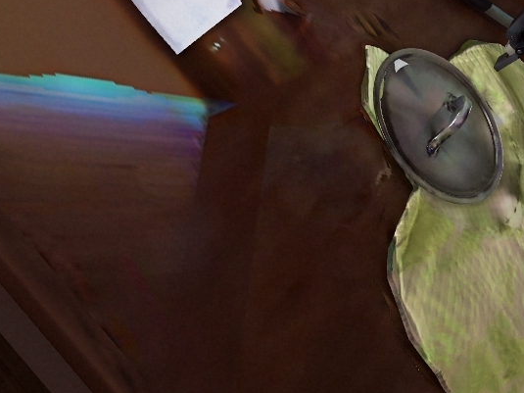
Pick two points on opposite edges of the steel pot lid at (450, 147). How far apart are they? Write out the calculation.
Actual size ≈ 19.5 cm
Edge pixels: (393, 52), (482, 200)
Apparent size = √((482 - 393)² + (200 - 52)²) = 173 px
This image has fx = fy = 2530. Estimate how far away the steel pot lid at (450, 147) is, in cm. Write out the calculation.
Distance from the camera = focal length · actual size / apparent size = 2530 · 19.5 / 173 = 285.2 cm
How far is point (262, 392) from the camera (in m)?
2.516
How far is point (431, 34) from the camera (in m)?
2.935
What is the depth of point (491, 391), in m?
2.746
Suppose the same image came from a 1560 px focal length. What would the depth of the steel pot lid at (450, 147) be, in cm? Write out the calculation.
Distance from the camera = focal length · actual size / apparent size = 1560 · 19.5 / 173 = 175.8 cm
